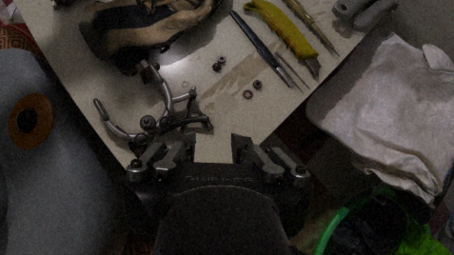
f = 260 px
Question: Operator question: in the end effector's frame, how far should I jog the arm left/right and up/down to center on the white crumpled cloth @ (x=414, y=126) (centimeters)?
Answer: Shift 38.4 cm right and 3.1 cm down.

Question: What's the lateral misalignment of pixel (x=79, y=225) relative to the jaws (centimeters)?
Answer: Probably 19.1 cm left.

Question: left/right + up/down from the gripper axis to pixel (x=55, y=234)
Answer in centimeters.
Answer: It's 22.7 cm left and 16.3 cm down in the gripper's frame.

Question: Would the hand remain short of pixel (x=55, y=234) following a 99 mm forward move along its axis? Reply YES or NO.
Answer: NO.

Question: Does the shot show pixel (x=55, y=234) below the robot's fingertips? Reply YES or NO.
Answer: YES.

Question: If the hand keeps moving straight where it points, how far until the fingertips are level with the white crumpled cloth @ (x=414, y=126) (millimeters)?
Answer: Around 149 mm to go.

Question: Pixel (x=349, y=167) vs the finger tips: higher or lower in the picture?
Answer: Pixel (x=349, y=167) is lower in the picture.

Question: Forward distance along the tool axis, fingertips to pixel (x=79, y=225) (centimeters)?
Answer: Estimated 5.8 cm.

